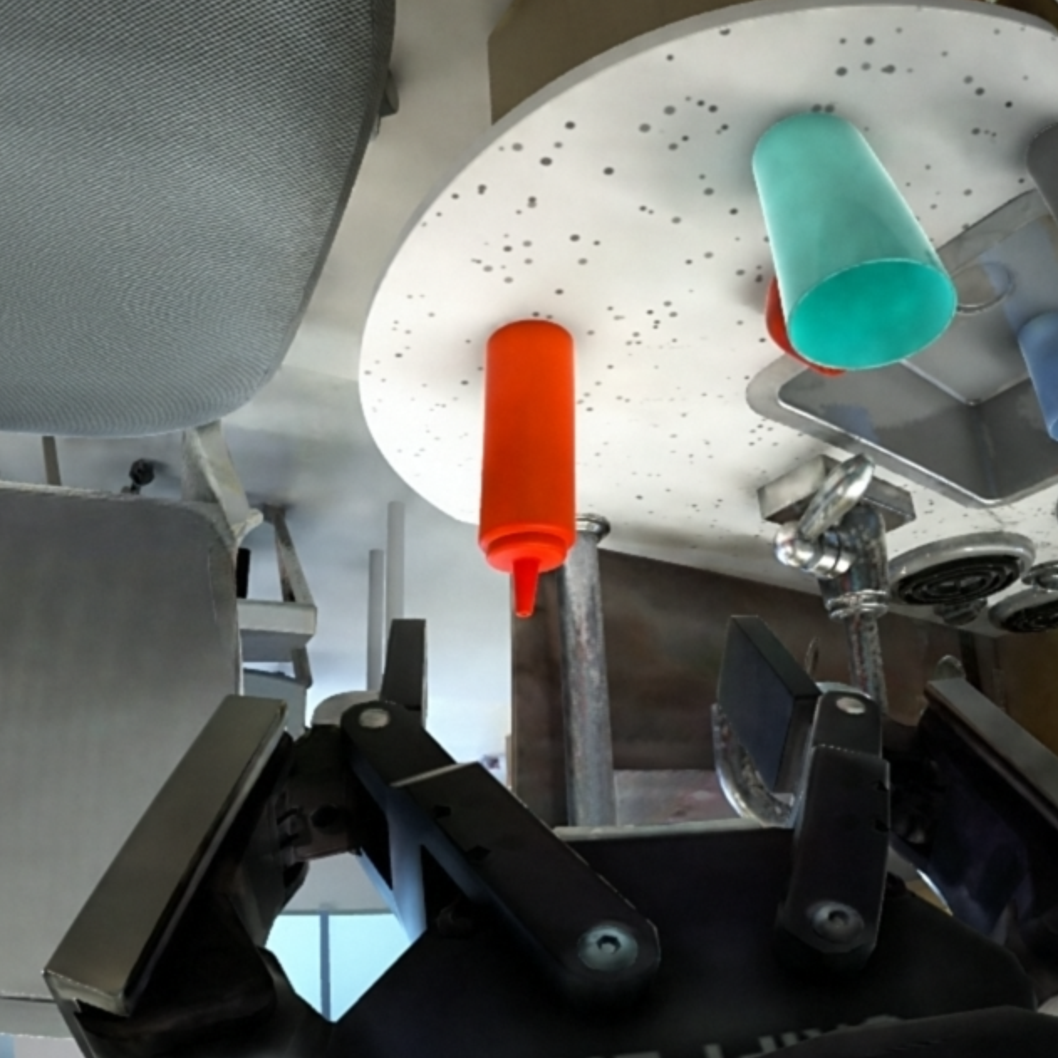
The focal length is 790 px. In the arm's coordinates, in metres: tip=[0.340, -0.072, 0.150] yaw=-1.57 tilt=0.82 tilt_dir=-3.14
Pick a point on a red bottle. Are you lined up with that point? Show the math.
Red bottle: at (520, 470)
Going straight down, the gripper lands at: (537, 179)
Error right in the picture ≈ -0.003 m
Error up in the picture ≈ -0.073 m
Picture right, in the arm's axes = (cos(yaw), sin(yaw)) = (cos(-1.57), sin(-1.57)) = (0.001, -1.000)
Picture up, in the arm's axes = (-sin(yaw), cos(yaw)) = (1.000, 0.001)
Move = error right × picture right + error up × picture up = -0.003 × (0.001, -1.000) + (-0.073) × (1.000, 0.001) = (-0.073, 0.003) m
New position = tip + move = (0.340, -0.072) + (-0.073, 0.003) = (0.267, -0.069) m
Length of the move = √((-0.073)² + 0.003²) = 0.073 m
Lined up (within 0.02 m)? 0.073 ≥ 0.02, so no
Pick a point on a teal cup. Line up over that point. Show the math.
Teal cup: at (860, 282)
Going straight down, the gripper lands at: (537, 179)
Error right in the picture ≈ 0.094 m
Error up in the picture ≈ 0.006 m (as if seen from straight overhead; perspective puts the point's pixel below the landing spot)
Picture right, in the arm's axes = (cos(yaw), sin(yaw)) = (cos(-1.57), sin(-1.57)) = (0.001, -1.000)
Picture up, in the arm's axes = (-sin(yaw), cos(yaw)) = (1.000, 0.001)
Move = error right × picture right + error up × picture up = 0.094 × (0.001, -1.000) + 0.006 × (1.000, 0.001) = (0.006, -0.094) m
New position = tip + move = (0.340, -0.072) + (0.006, -0.094) = (0.346, -0.166) m
Length of the move = √(0.006² + (-0.094)²) = 0.094 m
Lined up before the move (within 0.02 m)? 0.094 ≥ 0.02, so no
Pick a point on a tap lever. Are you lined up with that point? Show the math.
Tap lever: at (819, 550)
Going straight down, the gripper lands at: (537, 179)
Error right in the picture ≈ 0.164 m
Error up in the picture ≈ -0.186 m
Picture right, in the arm's axes = (cos(yaw), sin(yaw)) = (cos(-1.57), sin(-1.57)) = (0.001, -1.000)
Picture up, in the arm's axes = (-sin(yaw), cos(yaw)) = (1.000, 0.001)
Move = error right × picture right + error up × picture up = 0.164 × (0.001, -1.000) + (-0.186) × (1.000, 0.001) = (-0.186, -0.164) m
New position = tip + move = (0.340, -0.072) + (-0.186, -0.164) = (0.154, -0.236) m
Length of the move = √((-0.186)² + (-0.164)²) = 0.248 m
Lined up (within 0.02 m)? 0.248 ≥ 0.02, so no
